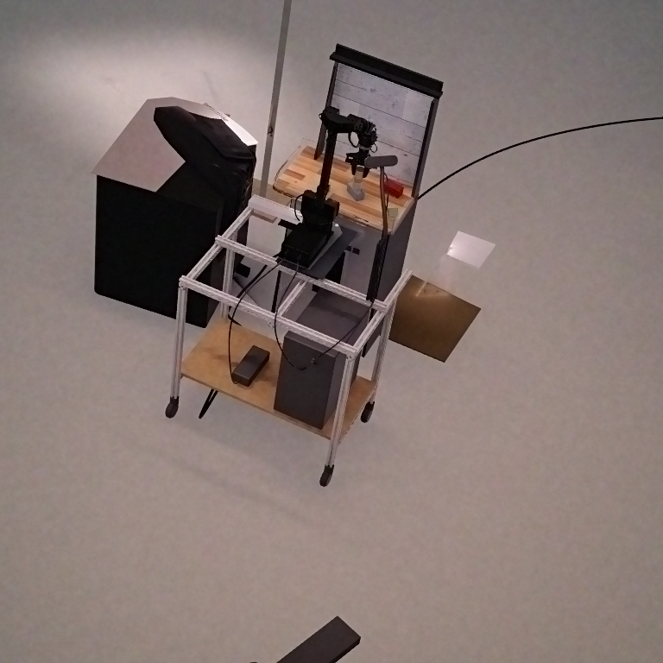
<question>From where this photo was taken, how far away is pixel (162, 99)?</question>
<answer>4.60 m.</answer>
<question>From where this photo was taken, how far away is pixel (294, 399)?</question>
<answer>4.03 m.</answer>
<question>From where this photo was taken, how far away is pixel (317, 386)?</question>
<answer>3.95 m.</answer>
